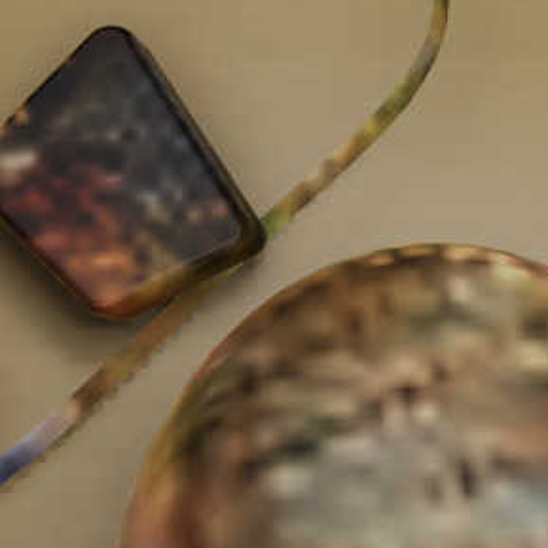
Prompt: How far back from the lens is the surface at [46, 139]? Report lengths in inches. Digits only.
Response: 17.3

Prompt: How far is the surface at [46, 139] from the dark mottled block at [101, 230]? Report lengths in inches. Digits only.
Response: 1.1

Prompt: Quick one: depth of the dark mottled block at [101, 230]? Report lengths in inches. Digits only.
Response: 16.8

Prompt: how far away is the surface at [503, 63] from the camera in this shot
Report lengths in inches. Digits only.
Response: 18.8

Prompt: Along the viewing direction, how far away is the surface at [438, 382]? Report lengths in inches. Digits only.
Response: 12.7

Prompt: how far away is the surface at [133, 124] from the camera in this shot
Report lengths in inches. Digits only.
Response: 17.5

